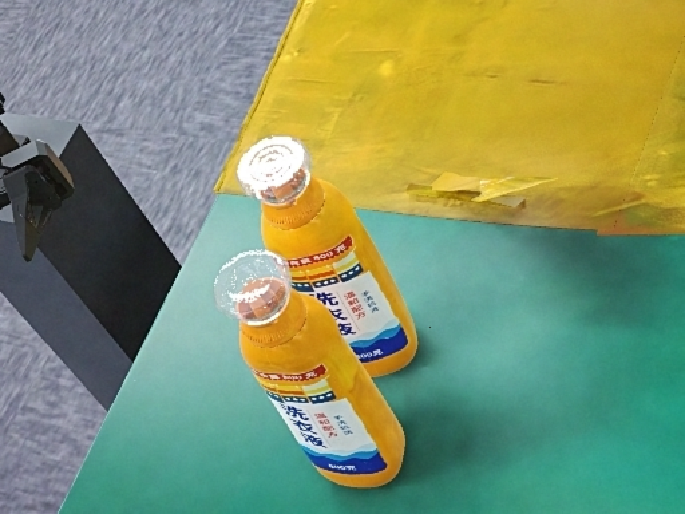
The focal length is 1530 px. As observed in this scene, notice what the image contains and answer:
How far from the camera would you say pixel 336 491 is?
1432mm

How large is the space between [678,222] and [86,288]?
0.684m

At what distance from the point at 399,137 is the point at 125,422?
42.6 centimetres

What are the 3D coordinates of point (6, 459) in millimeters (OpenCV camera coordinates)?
(-564, 340, 2564)

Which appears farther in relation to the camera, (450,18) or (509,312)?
(450,18)

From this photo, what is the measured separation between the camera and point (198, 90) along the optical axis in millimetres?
2940

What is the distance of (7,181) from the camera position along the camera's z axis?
50.91 inches

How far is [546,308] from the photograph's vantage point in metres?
1.474

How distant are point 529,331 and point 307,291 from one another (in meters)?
0.232

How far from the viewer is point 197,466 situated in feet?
4.927

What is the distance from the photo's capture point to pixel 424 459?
4.660 feet

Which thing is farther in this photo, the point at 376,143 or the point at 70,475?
the point at 70,475

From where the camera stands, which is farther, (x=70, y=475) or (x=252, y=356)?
(x=70, y=475)

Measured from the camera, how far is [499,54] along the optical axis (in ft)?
5.540

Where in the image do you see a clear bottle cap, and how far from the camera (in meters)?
[270,161], 1.287 meters

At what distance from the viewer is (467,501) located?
4.529 feet

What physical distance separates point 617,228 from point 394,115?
0.311 meters

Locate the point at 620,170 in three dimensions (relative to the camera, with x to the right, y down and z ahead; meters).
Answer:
(0.280, -0.087, 1.539)
